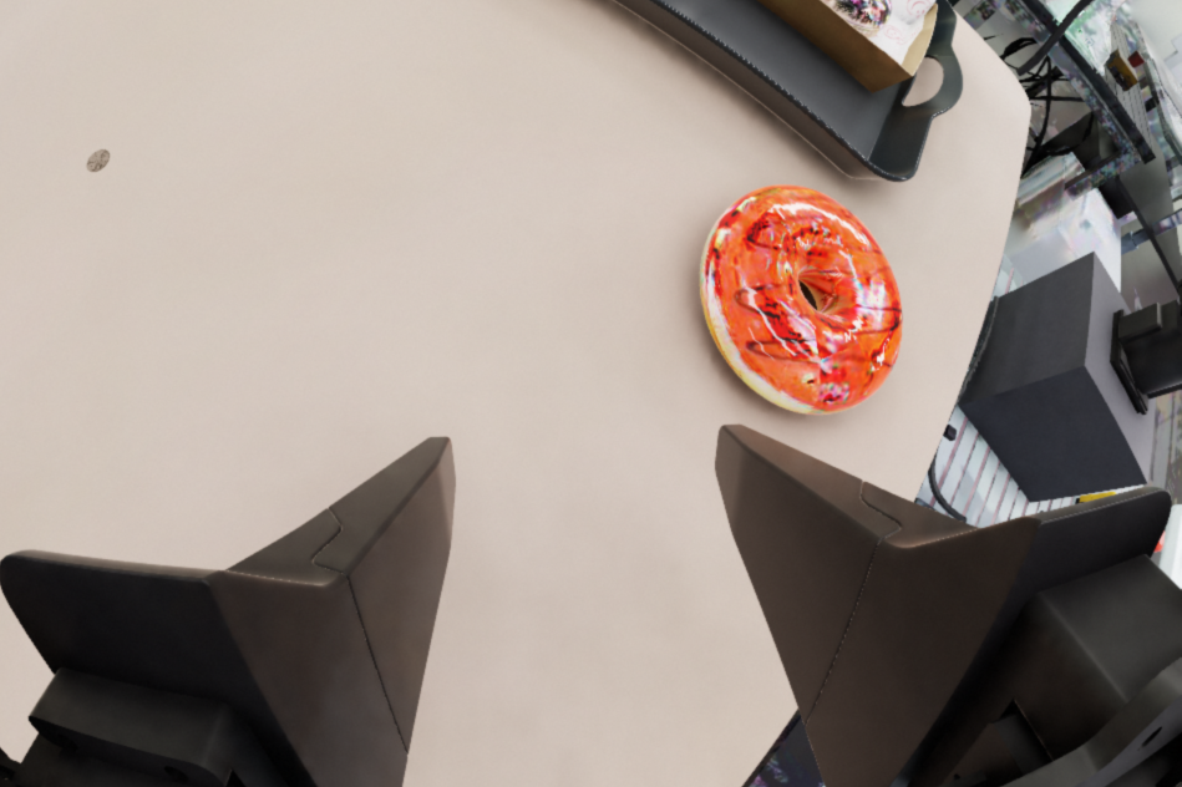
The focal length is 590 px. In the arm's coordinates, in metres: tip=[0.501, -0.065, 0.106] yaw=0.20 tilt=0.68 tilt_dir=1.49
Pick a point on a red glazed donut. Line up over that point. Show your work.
Red glazed donut: at (863, 336)
Spot straight below the gripper: (515, 489)
Gap right in the image: about 0.126 m
Gap up in the image: about 0.048 m
Image right, in the arm's axes = (cos(yaw), sin(yaw)) = (cos(0.20), sin(0.20)) = (0.980, 0.199)
Image up, in the arm's axes = (-sin(yaw), cos(yaw)) = (-0.199, 0.980)
Move = gap right * image right + gap up * image up = 0.126 * (0.980, 0.199) + 0.048 * (-0.199, 0.980) = (0.114, 0.072) m
Target = tip + move = (0.501, -0.065) + (0.114, 0.072) = (0.615, 0.007) m
Distance to move = sqrt(0.114^2 + 0.072^2) = 0.135 m
Already lined up (within 0.02 m)? 0.135 >= 0.02, so no
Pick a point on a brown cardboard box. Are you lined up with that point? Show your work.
Brown cardboard box: at (817, 21)
Spot straight below the gripper: (515, 489)
Gap right in the image: about 0.170 m
Gap up in the image: about 0.242 m
Image right, in the arm's axes = (cos(yaw), sin(yaw)) = (cos(0.20), sin(0.20)) = (0.980, 0.199)
Image up, in the arm's axes = (-sin(yaw), cos(yaw)) = (-0.199, 0.980)
Move = gap right * image right + gap up * image up = 0.170 * (0.980, 0.199) + 0.242 * (-0.199, 0.980) = (0.118, 0.271) m
Target = tip + move = (0.501, -0.065) + (0.118, 0.271) = (0.619, 0.206) m
Distance to move = sqrt(0.118^2 + 0.271^2) = 0.296 m
Lined up (within 0.02 m)? 0.296 >= 0.02, so no
